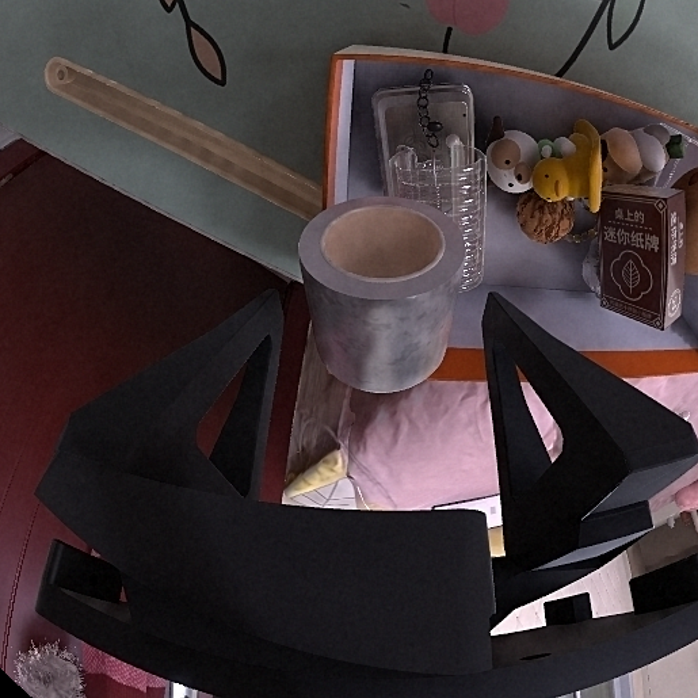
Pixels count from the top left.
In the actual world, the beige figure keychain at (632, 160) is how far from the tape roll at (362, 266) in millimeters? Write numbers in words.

One hundred twenty-one millimetres

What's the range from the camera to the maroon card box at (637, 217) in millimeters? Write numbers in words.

One hundred seventeen millimetres

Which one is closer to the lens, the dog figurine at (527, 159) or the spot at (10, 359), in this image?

The dog figurine at (527, 159)

